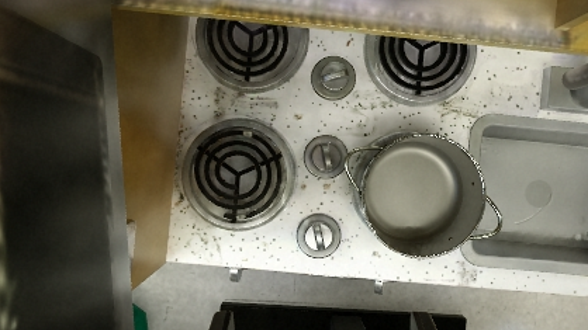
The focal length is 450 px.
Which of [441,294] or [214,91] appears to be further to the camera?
[441,294]

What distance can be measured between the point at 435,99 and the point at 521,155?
176 millimetres

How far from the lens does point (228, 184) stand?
51.9 centimetres

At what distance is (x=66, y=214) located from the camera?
21.3cm

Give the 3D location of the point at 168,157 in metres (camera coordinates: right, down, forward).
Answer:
(-0.141, -0.008, 0.503)

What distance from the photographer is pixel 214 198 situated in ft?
1.704

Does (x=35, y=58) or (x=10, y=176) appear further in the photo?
(x=35, y=58)

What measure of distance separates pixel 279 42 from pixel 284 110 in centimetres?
8.0

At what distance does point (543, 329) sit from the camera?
1.112 m

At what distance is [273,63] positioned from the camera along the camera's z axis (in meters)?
0.517

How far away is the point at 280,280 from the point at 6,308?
0.974 metres

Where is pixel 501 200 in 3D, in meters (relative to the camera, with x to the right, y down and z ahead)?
(0.284, 0.048, 0.604)

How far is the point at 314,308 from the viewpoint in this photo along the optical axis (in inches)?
42.83

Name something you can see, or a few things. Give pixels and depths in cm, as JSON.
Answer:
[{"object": "silver pot", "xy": [415, 200], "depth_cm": 51.8}, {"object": "hob knob", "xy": [329, 156], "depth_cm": 51.5}]

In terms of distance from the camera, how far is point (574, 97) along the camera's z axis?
51.0 cm

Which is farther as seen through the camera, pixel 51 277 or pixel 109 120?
pixel 109 120

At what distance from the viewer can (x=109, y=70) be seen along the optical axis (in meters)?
0.275

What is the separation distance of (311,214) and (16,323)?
38.8 cm
